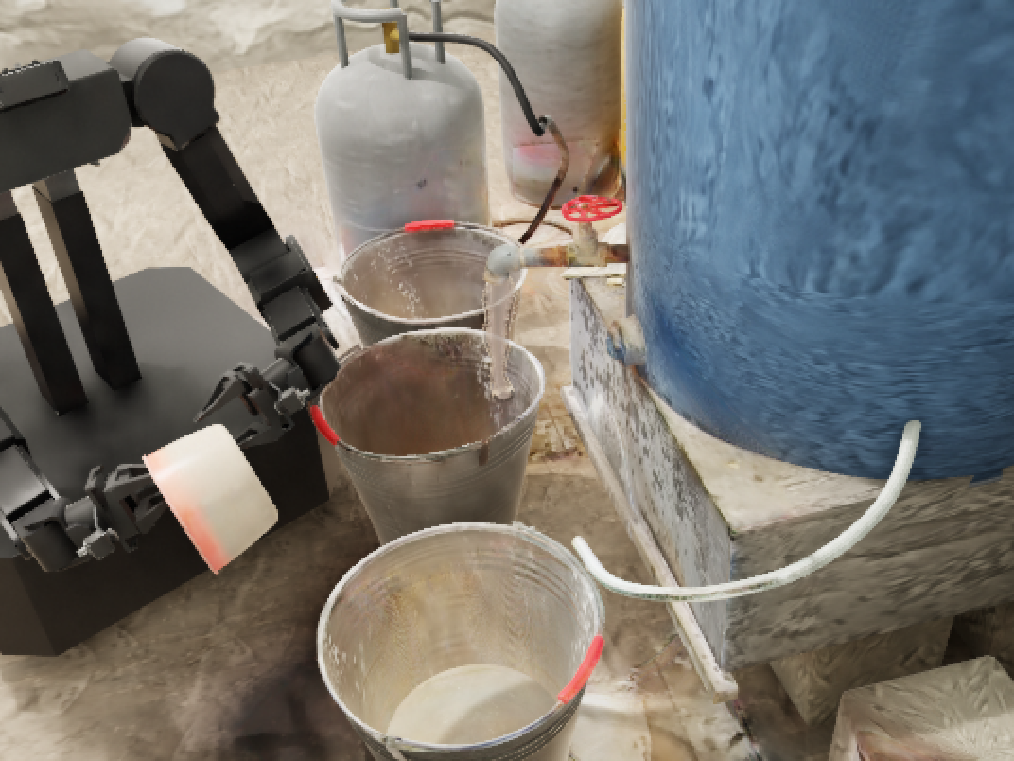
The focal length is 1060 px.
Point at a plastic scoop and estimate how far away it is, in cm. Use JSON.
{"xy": [203, 466], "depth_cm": 118.5}
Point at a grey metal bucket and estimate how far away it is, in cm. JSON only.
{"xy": [483, 602], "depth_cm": 143.3}
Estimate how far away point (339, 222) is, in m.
2.155
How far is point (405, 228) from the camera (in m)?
2.020
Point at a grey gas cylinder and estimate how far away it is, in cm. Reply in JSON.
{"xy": [422, 116], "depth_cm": 196.9}
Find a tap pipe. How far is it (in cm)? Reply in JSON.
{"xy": [594, 252], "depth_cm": 135.8}
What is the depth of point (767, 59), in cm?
98.6
